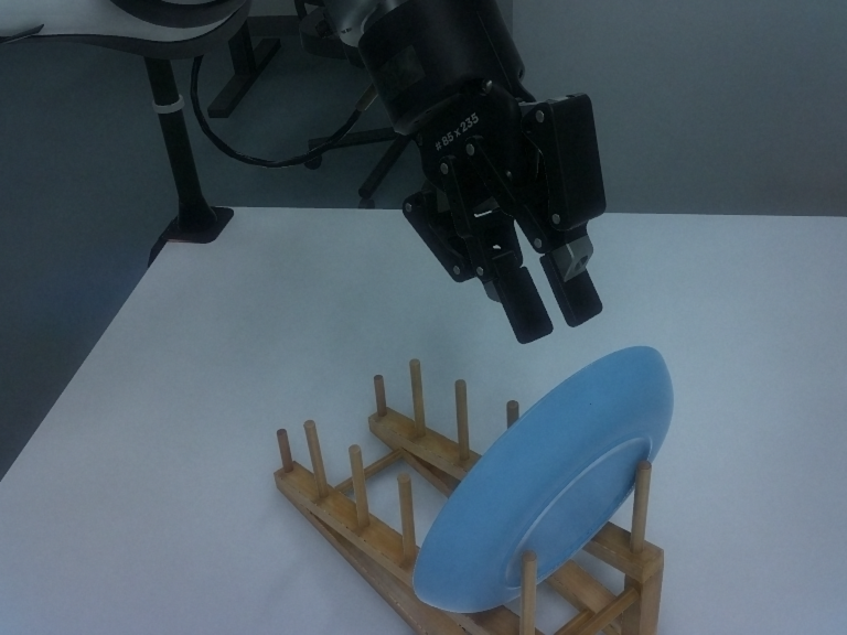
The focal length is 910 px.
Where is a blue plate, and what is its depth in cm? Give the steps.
Pixel: (568, 491)
Edge pixels: (429, 603), (667, 366)
Apparent span = √((667 - 429)² + (603 - 366)²) = 336 px
Physical span ≈ 18.4 cm
Depth = focal length · physical span / apparent span = 910 · 18.4 / 336 = 49.8 cm
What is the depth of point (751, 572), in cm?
67.2
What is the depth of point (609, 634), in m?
0.637
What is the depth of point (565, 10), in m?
1.444
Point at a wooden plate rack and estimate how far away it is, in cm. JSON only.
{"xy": [347, 520], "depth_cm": 68.1}
